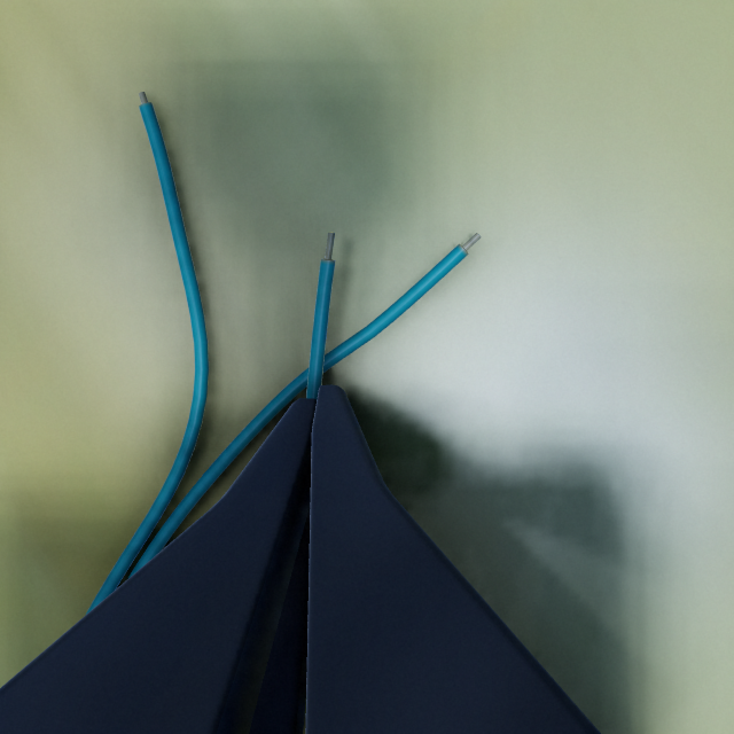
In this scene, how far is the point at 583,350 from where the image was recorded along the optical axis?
4.82 inches

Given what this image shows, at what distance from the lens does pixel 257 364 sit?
0.417 feet

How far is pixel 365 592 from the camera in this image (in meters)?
0.066

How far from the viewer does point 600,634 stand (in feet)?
0.410

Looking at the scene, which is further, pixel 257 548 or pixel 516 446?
pixel 516 446

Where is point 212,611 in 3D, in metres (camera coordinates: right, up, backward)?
(-0.013, -0.020, -0.067)

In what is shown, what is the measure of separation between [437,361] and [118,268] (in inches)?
2.02

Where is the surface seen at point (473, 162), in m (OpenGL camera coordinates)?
(0.016, 0.030, -0.122)

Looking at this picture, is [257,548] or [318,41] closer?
[257,548]

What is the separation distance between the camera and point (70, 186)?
0.420 ft

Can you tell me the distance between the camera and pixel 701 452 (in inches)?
4.79

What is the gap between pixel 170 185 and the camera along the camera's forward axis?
12.4 centimetres

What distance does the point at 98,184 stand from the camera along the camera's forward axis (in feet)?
0.419

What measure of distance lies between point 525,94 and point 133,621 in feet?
0.300

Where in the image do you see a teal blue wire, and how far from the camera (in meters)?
[315, 373], 0.121 meters

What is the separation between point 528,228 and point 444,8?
3.5 centimetres

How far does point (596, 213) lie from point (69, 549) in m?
0.097
